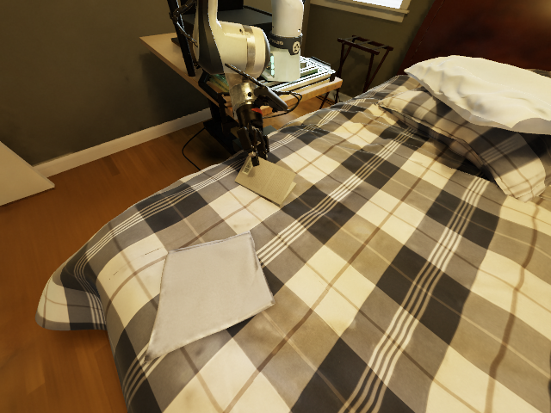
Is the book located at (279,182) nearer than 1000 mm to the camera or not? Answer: yes
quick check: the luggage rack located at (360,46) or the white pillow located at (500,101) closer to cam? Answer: the white pillow
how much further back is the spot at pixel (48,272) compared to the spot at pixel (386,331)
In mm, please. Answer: about 647 mm
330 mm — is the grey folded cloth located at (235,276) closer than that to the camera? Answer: no
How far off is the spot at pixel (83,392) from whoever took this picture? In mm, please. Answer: about 782 mm
